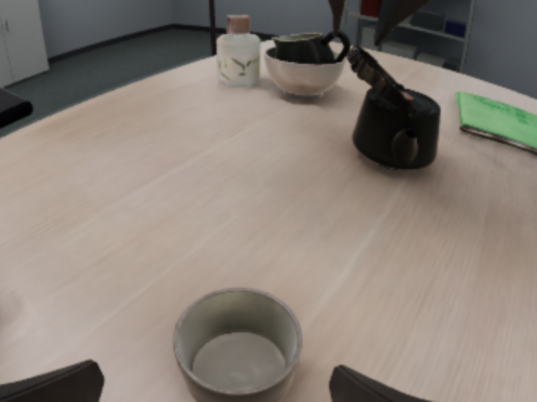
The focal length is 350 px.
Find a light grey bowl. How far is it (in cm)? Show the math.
Location: (324, 77)
Endpoints: (267, 69), (337, 81)
Size in pixels = sqrt((337 - 267)**2 + (81 - 69)**2) = 71 px
Actual size ~ 9.7 cm
Depth = focal length * actual size / size in pixels = 350 * 9.7 / 71 = 47.8 cm
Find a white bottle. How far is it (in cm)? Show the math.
Location: (244, 73)
Endpoints: (238, 35), (238, 87)
Size in pixels = 87 - 35 = 52 px
Actual size ~ 7.8 cm
Depth = focal length * actual size / size in pixels = 350 * 7.8 / 52 = 52.5 cm
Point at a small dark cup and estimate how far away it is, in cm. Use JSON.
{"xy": [239, 338], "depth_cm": 17.8}
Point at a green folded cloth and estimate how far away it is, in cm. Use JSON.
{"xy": [497, 123], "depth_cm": 40.5}
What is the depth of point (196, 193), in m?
0.304
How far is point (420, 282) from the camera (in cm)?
21.4
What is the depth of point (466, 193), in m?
0.296
